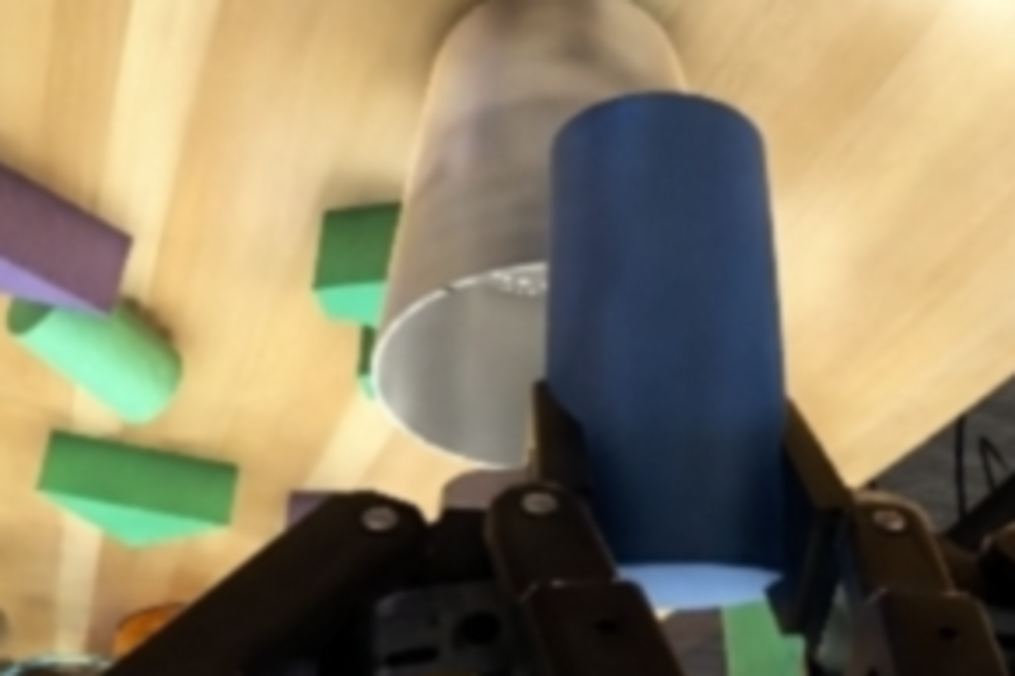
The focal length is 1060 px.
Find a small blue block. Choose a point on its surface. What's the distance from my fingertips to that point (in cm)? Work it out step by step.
Where the fingertips would meet: at (655, 440), depth ≈ 16.9 cm
Small blue block: at (670, 502), depth ≈ 13.7 cm
Forward = object depth − fingertip depth = 13.7 − 16.9 = -3.2 cm
Right of the fingertips ≈ -0.3 cm
Down from the fingertips ≈ 0.5 cm
Straight-line distance = √(forward² + right² + down²) = √((-3.2)² + (-0.3)² + 0.5²) = 3.3 cm
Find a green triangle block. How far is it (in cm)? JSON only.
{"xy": [173, 499], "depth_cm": 53.3}
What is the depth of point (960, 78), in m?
0.325
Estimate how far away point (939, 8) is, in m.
0.302
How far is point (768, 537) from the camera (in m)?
0.139
